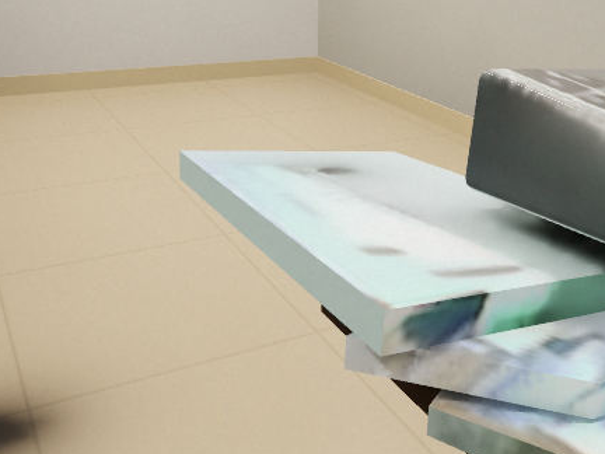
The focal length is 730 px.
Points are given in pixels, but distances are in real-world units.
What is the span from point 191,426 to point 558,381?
1267mm

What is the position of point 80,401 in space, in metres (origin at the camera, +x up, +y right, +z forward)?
(-0.333, -0.420, 1.443)

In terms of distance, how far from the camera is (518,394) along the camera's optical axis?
0.580 ft

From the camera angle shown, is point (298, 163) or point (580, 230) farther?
point (298, 163)

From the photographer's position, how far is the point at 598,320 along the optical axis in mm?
200

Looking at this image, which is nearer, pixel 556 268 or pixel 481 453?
pixel 481 453

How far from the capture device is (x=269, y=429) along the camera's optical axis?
1.35 meters

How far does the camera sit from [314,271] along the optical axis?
8.09 inches

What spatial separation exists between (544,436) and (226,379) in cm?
137.2

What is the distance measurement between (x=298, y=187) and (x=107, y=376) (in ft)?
4.42

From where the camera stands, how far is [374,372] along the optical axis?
7.42 inches

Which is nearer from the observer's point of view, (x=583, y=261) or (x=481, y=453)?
(x=481, y=453)

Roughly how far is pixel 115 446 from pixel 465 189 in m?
1.19

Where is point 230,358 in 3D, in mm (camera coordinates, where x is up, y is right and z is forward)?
(-277, -150, 1569)

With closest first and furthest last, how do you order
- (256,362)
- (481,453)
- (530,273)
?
1. (481,453)
2. (530,273)
3. (256,362)

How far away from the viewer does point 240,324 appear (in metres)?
1.69

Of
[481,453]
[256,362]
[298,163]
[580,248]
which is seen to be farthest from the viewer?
[256,362]

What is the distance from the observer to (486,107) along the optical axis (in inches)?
8.81

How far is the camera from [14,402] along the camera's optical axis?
1.44 meters

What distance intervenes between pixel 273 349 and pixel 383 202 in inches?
54.10

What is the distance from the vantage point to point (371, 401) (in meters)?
1.42

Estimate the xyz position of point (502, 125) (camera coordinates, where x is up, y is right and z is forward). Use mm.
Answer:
(31, 61, 219)

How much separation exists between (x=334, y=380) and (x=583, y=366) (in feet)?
4.40
